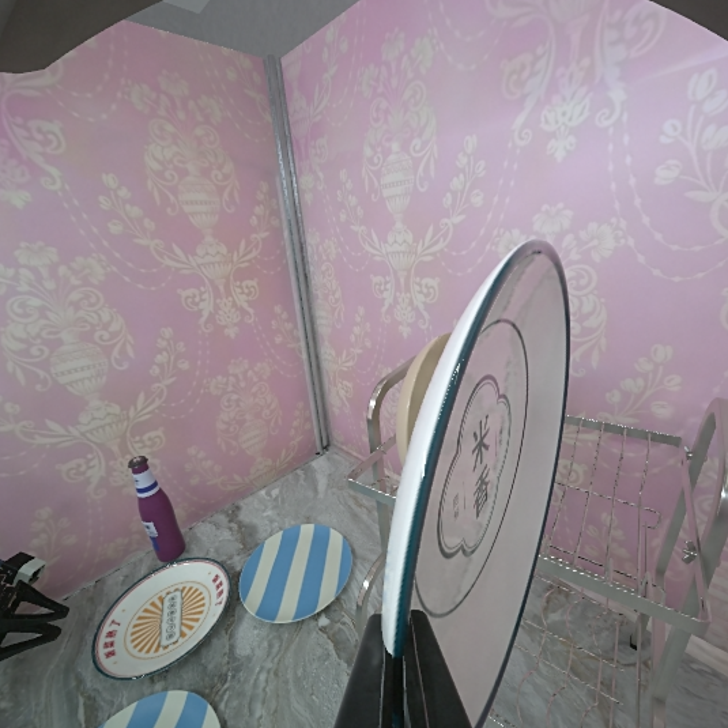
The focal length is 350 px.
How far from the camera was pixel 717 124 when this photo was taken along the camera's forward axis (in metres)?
0.34

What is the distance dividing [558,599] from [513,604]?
1.629 feet

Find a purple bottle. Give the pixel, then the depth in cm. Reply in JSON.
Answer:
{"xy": [162, 539], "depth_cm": 68.0}

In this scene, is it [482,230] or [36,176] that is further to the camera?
[36,176]

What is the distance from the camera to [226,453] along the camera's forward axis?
0.89 metres

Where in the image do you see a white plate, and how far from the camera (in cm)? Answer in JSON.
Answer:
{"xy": [162, 603], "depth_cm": 61.1}

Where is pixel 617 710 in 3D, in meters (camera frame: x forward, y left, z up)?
(0.410, -0.316, -0.432)

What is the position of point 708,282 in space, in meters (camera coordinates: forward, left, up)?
(0.372, -0.380, 0.089)

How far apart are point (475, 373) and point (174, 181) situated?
79.3 centimetres

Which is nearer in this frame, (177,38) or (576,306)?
(576,306)

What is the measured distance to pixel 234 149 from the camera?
776 mm

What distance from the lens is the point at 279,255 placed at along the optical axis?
88.5cm

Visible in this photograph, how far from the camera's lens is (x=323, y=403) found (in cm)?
103.0

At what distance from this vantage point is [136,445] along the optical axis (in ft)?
2.47

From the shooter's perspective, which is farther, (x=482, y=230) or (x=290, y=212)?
(x=290, y=212)

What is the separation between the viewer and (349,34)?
0.63 meters

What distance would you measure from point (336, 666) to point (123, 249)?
2.571 feet

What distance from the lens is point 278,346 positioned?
92.8 centimetres

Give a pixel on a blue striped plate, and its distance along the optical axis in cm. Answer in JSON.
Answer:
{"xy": [305, 573], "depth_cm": 63.6}

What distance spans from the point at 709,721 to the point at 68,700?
2.726 feet
